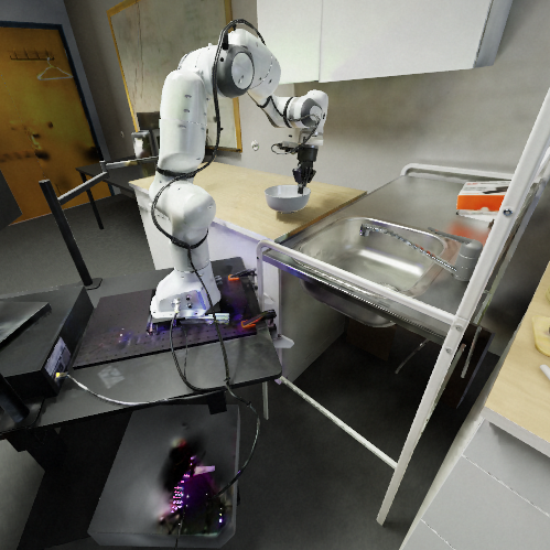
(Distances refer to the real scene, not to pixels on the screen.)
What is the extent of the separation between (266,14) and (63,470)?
2.233 meters

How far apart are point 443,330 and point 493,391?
0.465 feet

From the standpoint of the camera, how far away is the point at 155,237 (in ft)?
5.866

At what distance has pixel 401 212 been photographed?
46.06 inches

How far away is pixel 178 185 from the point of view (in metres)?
0.671

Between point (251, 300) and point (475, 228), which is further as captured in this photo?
point (475, 228)

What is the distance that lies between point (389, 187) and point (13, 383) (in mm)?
1557

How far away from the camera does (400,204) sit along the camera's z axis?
48.74 inches

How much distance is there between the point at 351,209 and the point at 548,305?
2.182 feet

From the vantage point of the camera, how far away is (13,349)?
26.05 inches

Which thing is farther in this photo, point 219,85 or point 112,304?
point 112,304

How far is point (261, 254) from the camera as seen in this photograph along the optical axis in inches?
35.56

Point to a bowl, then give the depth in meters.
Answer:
(287, 193), 1.167 meters

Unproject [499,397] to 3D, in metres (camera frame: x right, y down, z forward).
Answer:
(0.359, 0.195, 0.521)

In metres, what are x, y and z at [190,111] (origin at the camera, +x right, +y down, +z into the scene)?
(-0.192, -0.368, 0.600)

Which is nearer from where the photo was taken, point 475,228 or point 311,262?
point 311,262

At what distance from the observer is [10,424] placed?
60.4 centimetres

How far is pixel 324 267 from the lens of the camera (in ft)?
2.442
